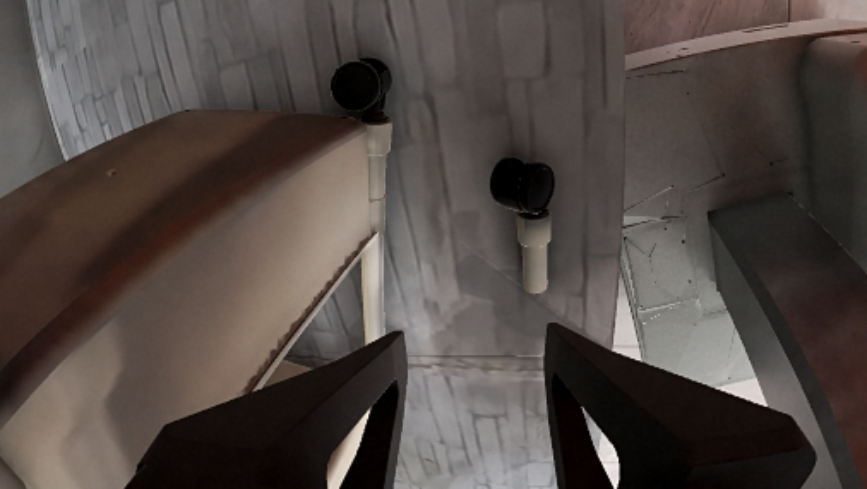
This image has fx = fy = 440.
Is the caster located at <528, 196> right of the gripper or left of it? right
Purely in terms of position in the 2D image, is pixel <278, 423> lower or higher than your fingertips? lower
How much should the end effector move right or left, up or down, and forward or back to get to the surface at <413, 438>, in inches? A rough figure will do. left: 3, then down: 10, then forward: 8
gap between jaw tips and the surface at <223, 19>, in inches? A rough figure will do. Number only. 11
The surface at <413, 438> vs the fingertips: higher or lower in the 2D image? lower
